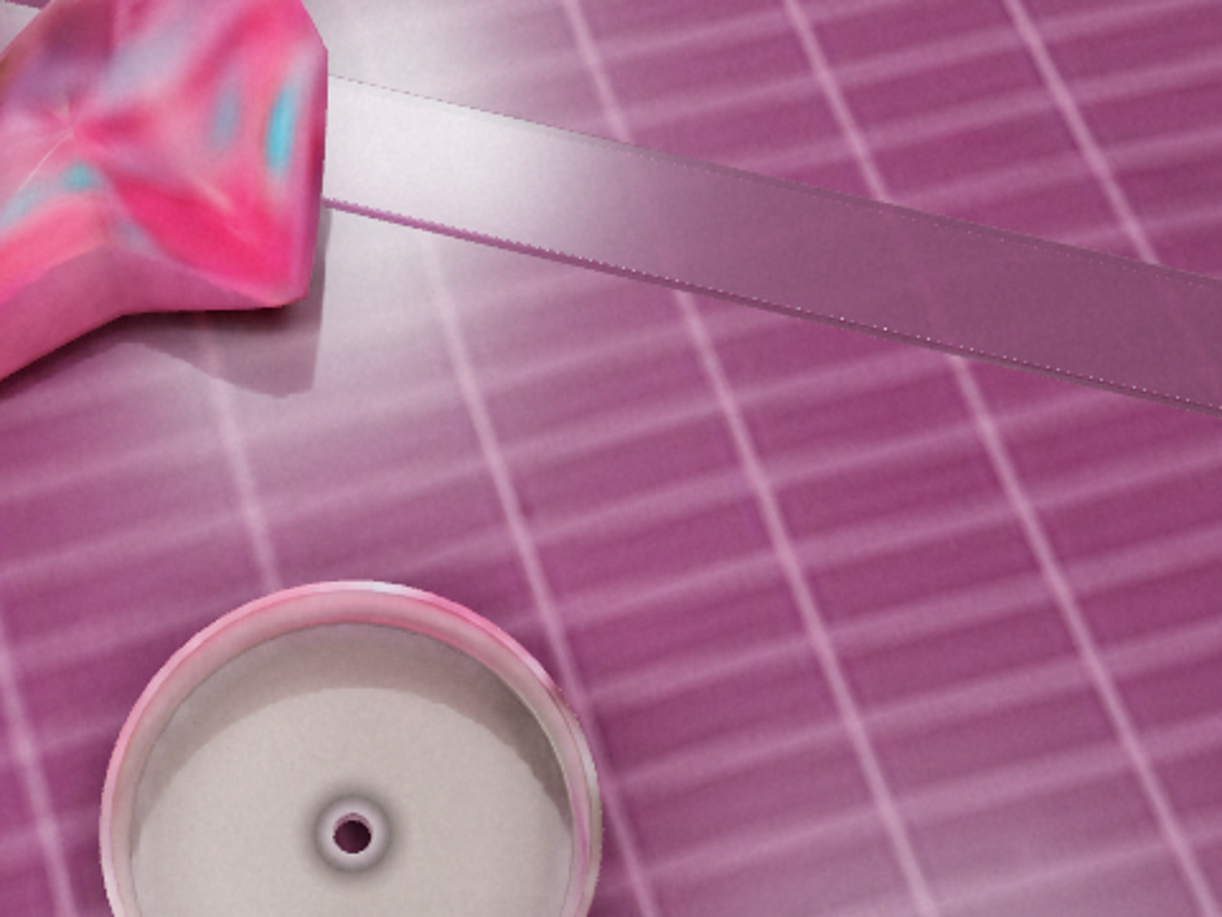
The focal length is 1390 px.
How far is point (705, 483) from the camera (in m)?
0.175
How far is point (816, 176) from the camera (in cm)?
19.0
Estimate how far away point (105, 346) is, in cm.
17.7
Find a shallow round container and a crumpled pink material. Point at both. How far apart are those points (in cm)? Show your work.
Shallow round container: at (423, 740), depth: about 15.7 cm
Crumpled pink material: at (194, 110), depth: about 17.1 cm
Difference across the image: about 8.1 cm
Depth difference = 17.1 - 15.7 = 1.4 cm
Total distance = sqrt(difference across the image^2 + depth difference^2) = sqrt(8.1^2 + 1.4^2) = 8.2 cm
